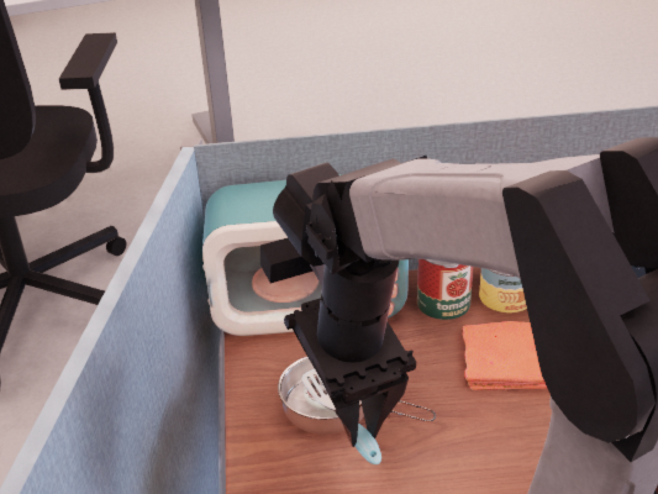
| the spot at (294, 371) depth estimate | 924 millimetres |
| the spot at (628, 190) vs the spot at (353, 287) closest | the spot at (628, 190) |
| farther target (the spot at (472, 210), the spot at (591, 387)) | the spot at (472, 210) |
